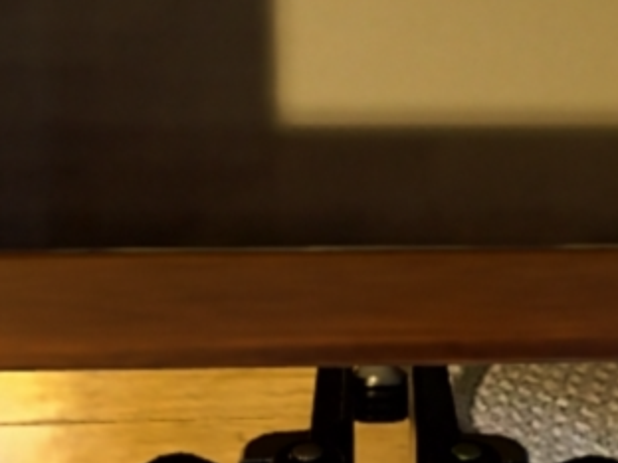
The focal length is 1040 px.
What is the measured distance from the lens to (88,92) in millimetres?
346

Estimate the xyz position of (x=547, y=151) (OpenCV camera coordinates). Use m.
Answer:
(0.081, -0.027, 0.351)

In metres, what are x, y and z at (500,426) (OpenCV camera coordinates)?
(0.189, 0.192, 1.003)

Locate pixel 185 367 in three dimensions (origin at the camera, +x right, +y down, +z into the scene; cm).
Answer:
(-1.7, 1.9, 14.0)

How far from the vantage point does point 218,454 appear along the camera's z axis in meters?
1.103

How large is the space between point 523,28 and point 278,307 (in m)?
0.237

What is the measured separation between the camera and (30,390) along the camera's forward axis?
110.0cm

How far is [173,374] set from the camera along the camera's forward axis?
43.44 inches

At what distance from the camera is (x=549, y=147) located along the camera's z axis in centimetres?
35.1

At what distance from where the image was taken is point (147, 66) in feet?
1.137

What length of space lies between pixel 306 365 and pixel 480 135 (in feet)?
0.731

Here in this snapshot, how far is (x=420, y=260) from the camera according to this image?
14.1 centimetres

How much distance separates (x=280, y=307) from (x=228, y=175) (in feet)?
0.688

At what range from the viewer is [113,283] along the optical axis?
0.140m

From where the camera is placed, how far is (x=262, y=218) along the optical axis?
0.347m
